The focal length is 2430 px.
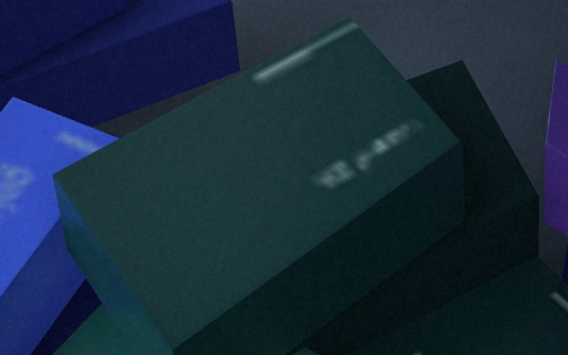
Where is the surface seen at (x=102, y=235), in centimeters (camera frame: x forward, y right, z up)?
(55.9, -4.2, -1.3)

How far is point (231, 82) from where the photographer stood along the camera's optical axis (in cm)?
59.3

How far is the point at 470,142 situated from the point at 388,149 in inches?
1.84

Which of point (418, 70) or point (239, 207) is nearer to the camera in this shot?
point (239, 207)

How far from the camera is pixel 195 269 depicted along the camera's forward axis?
0.550 meters

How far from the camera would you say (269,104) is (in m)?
0.586

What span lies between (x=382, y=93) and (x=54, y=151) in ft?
0.280

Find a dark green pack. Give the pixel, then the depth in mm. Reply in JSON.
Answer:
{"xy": [347, 176], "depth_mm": 567}

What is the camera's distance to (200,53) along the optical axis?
697 millimetres

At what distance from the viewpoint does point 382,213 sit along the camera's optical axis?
564 mm

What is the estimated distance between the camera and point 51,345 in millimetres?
602

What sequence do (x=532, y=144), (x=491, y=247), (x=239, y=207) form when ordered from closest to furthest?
(x=239, y=207), (x=491, y=247), (x=532, y=144)

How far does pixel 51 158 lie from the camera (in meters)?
0.607

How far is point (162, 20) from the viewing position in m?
0.685

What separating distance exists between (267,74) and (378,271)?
5.7 cm

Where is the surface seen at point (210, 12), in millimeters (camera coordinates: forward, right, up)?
(689, -21, 47)

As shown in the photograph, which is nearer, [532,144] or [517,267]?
[517,267]

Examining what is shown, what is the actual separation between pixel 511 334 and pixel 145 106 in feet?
0.503
